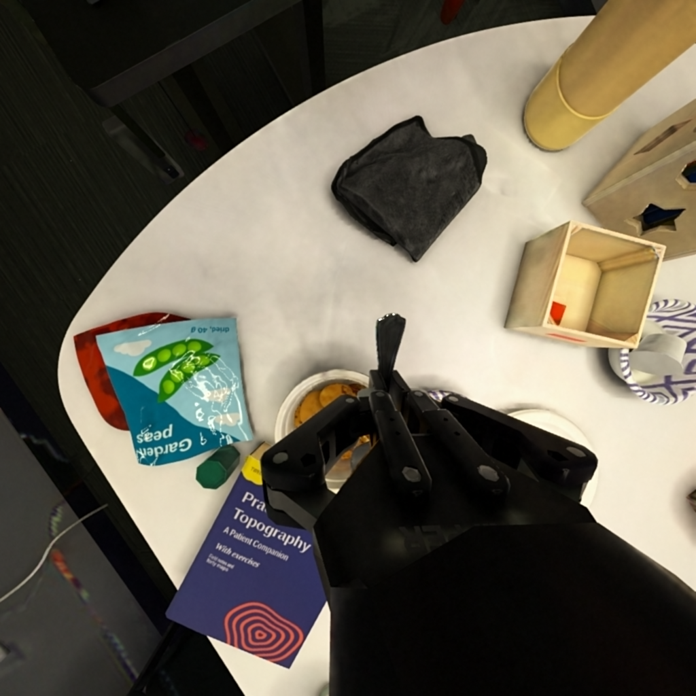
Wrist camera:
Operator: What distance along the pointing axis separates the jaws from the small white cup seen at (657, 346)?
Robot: Around 11.3 centimeters
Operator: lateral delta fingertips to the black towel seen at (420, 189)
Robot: Right by 7.2 centimeters
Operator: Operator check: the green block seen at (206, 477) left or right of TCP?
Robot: Left
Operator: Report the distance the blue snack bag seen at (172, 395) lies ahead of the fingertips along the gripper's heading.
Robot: Around 8.8 centimeters
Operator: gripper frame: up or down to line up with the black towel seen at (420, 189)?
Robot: Up
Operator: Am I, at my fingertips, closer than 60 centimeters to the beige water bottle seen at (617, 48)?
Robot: Yes
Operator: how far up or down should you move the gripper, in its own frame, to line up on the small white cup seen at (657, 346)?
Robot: Down by 1.1 centimeters
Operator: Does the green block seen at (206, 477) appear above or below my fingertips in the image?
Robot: Below
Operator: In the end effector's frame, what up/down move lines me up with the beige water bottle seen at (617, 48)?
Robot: Up by 29.6 centimeters
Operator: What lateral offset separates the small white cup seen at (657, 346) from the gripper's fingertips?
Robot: Right by 41.8 centimeters
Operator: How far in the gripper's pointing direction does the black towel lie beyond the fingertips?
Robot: Around 15.8 centimeters
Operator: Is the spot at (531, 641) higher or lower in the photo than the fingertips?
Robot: Lower
